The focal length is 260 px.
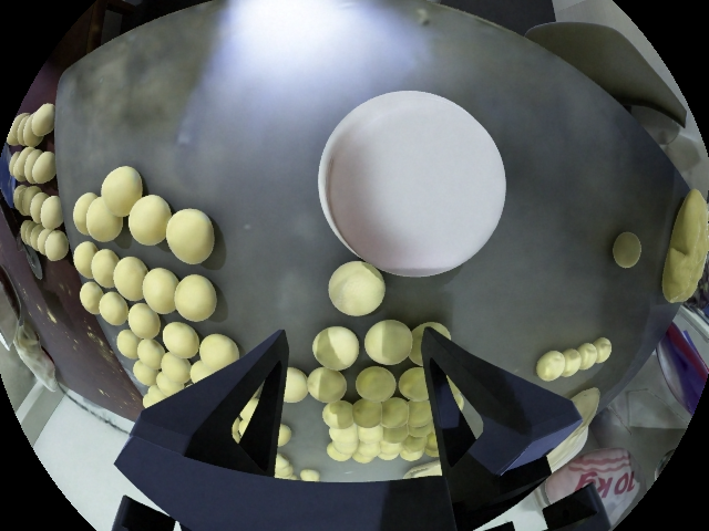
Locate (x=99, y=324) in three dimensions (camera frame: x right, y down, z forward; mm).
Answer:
(-317, 74, 197)

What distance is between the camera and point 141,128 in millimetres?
108

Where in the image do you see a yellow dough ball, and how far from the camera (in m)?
(555, 358), 0.185 m

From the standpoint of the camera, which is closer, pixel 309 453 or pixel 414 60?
pixel 414 60

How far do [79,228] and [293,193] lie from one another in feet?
0.60

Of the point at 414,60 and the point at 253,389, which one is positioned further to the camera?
the point at 414,60

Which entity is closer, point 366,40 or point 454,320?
point 366,40

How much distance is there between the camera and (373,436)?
0.22 metres

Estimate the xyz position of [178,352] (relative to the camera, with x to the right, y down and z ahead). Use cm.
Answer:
(-14.1, 7.0, 16.3)

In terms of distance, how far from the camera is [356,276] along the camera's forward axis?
0.442 ft

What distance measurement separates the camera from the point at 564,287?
0.540ft

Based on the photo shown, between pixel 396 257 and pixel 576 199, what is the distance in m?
0.16

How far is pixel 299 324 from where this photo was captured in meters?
0.18

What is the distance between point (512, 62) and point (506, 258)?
0.13 metres

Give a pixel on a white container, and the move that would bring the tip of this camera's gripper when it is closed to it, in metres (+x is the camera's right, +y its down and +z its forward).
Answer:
(401, 181), offset (0.015, -0.061, -0.038)

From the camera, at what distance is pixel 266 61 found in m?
0.10

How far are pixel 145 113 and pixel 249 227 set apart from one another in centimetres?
11.1

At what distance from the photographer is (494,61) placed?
0.10 m

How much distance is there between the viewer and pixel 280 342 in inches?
4.04
